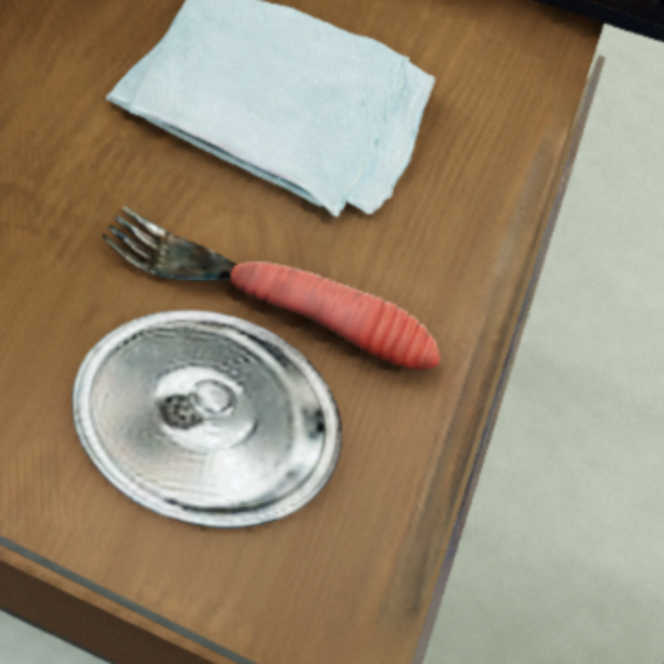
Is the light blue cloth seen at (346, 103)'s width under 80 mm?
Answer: No.
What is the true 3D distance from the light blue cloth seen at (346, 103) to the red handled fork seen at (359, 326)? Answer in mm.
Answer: 132 mm.
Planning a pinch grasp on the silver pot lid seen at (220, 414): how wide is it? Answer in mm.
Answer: 96 mm.
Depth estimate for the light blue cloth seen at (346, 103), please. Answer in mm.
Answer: 743 mm.
